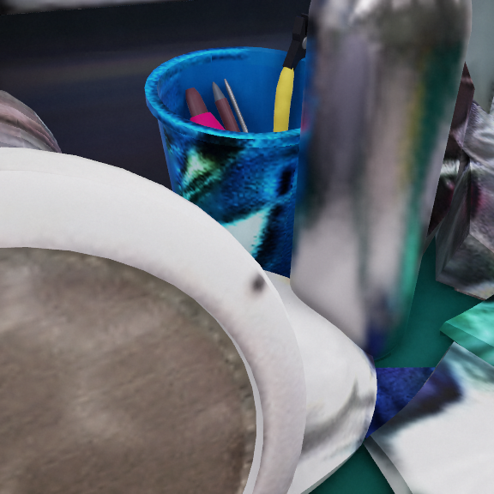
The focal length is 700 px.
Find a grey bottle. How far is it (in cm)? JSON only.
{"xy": [346, 180], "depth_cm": 31.5}
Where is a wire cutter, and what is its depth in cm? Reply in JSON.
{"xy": [300, 39], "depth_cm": 42.0}
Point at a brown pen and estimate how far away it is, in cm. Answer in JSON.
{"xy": [225, 109], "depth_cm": 43.3}
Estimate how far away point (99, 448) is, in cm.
20.8
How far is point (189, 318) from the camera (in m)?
0.205
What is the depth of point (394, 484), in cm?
32.5
